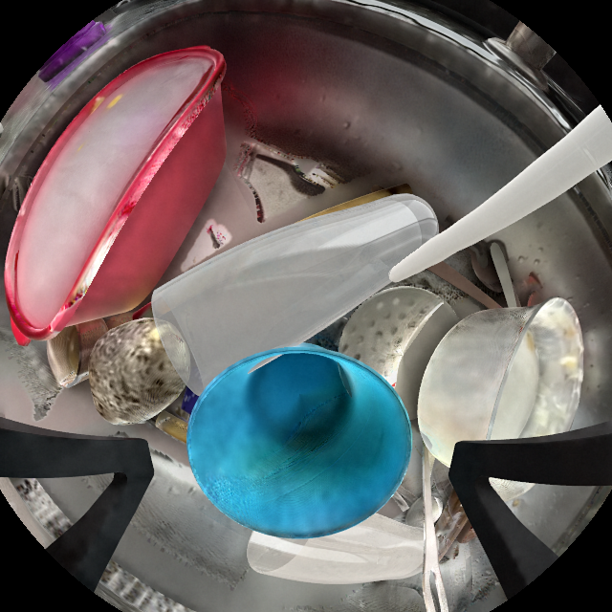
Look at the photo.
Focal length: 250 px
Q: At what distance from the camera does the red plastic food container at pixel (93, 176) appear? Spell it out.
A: nine centimetres
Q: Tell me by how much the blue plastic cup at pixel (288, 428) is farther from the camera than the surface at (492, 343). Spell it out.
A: six centimetres
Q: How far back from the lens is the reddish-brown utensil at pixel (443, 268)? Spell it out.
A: seventeen centimetres
